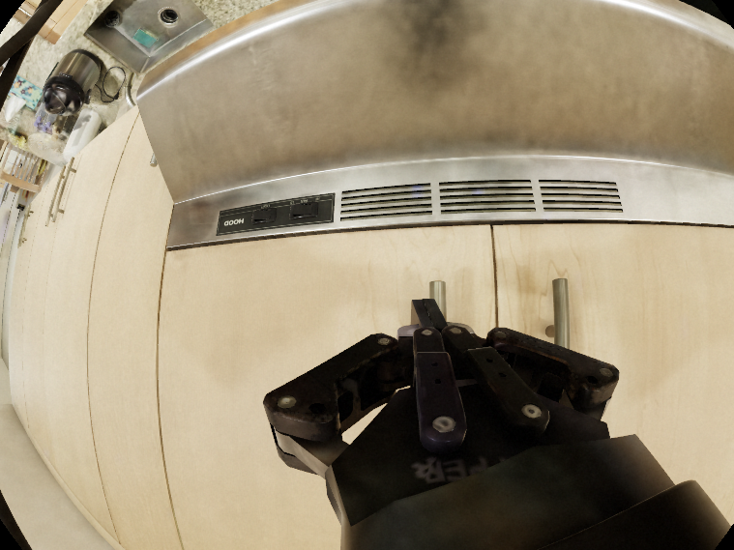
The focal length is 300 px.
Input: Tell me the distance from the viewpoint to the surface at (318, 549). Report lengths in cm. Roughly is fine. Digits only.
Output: 22
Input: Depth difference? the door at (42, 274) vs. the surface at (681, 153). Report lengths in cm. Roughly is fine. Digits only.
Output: 38
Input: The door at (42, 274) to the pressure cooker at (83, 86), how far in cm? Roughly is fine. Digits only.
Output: 84
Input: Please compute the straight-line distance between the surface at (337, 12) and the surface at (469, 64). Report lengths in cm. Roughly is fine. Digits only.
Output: 10
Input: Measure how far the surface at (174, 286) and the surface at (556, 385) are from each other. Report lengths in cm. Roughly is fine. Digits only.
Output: 39
